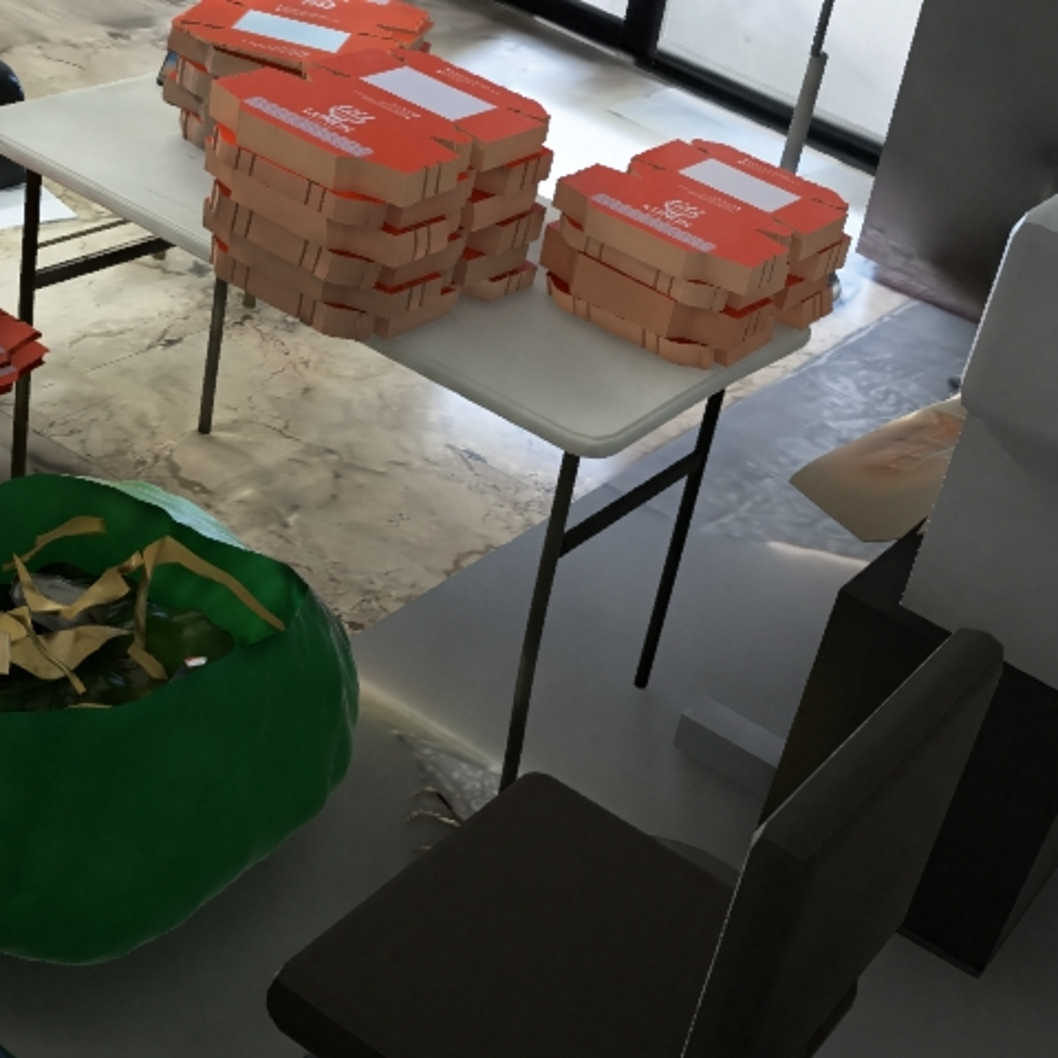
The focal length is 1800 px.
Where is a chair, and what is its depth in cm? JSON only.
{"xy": [578, 922], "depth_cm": 188.0}
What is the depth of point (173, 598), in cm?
265.9
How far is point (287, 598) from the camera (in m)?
2.590
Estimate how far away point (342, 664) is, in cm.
270.6
